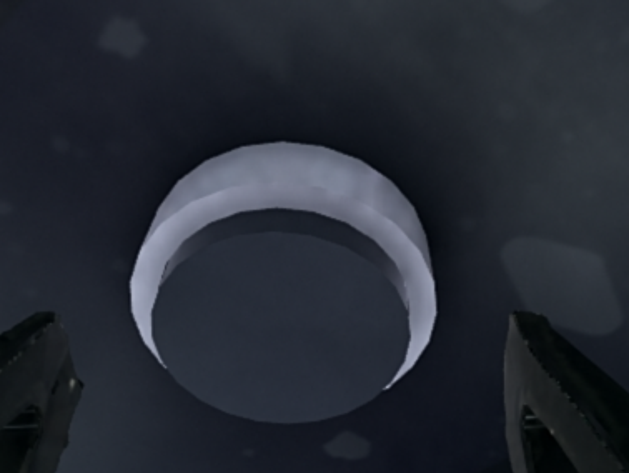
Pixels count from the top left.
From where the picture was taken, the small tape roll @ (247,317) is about eleven centimetres away.
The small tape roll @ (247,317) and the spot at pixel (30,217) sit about five centimetres from each other.
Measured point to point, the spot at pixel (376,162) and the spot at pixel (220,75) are three centimetres apart.
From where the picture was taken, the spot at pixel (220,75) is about ten centimetres away.
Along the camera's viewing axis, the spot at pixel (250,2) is ten centimetres out.
